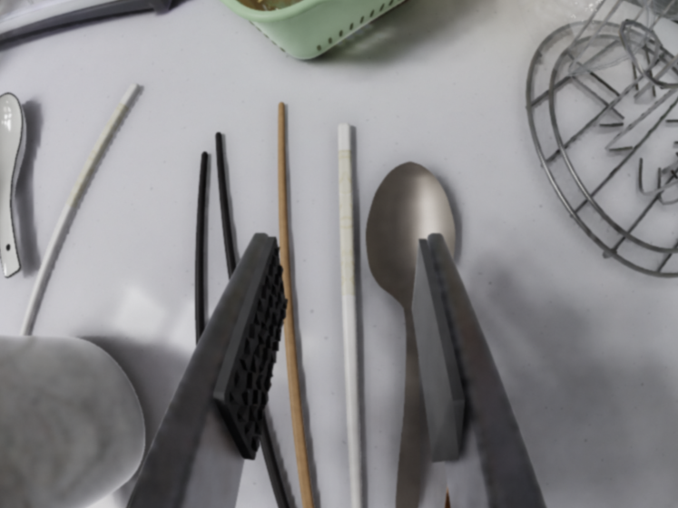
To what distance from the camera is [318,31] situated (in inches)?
5.94

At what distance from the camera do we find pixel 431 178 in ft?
0.502

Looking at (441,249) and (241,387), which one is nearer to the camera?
(241,387)

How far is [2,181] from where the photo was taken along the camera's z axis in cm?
18.0

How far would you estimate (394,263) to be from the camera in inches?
6.31

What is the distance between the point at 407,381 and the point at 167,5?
0.253m

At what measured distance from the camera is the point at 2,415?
80 millimetres

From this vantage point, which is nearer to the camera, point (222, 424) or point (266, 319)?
point (222, 424)

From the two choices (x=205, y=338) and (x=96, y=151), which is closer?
(x=205, y=338)

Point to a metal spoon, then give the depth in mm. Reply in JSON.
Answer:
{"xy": [394, 220], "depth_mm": 160}

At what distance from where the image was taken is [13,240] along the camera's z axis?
0.166 meters

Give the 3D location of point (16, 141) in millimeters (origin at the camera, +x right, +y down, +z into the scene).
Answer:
(-219, -68, 189)

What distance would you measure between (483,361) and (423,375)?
0.027 m

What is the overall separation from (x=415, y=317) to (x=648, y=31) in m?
0.126

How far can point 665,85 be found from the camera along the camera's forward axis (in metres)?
0.079

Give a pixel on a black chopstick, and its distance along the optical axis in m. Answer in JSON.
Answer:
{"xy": [199, 252], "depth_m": 0.166}

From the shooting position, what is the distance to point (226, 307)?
0.075 metres

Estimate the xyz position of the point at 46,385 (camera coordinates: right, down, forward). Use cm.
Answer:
(-10.5, 5.0, 10.6)

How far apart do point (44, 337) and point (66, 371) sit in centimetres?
2.7
